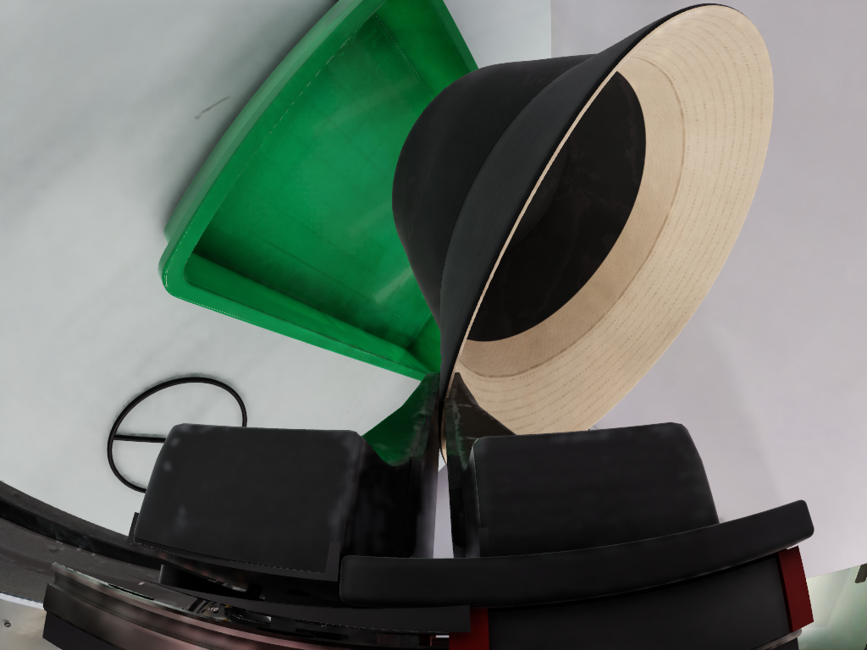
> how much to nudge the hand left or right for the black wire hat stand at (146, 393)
23.1 centimetres left
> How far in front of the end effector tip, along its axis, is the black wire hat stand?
5.9 centimetres
